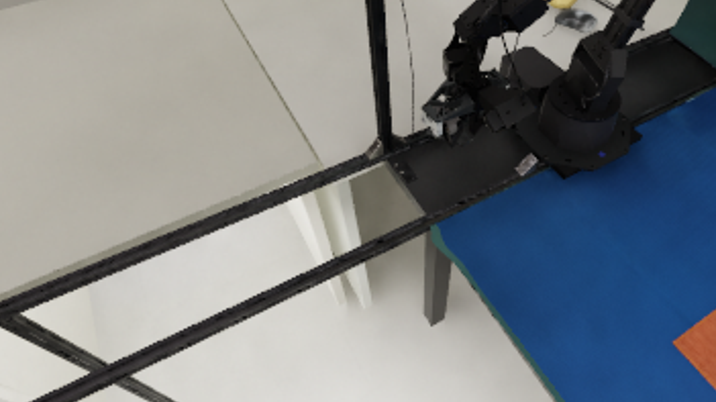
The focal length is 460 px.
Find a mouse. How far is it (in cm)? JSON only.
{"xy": [568, 19], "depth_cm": 110.6}
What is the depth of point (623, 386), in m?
0.60
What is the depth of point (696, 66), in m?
1.00
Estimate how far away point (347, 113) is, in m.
0.95
